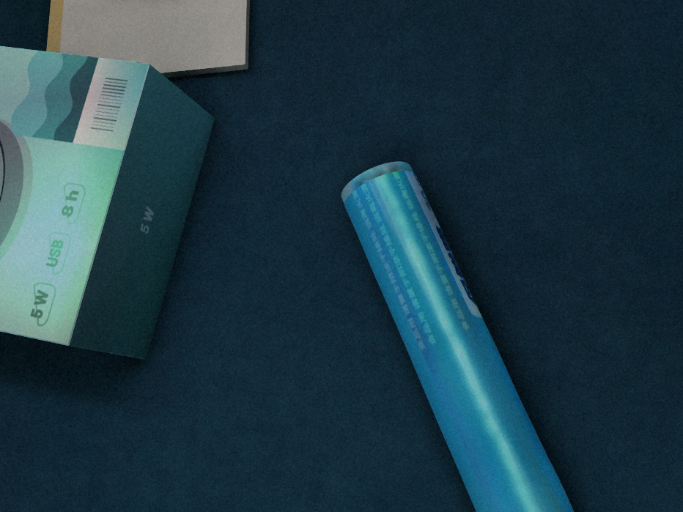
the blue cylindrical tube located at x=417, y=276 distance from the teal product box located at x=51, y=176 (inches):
8
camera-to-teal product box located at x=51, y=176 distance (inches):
18
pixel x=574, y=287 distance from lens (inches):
18
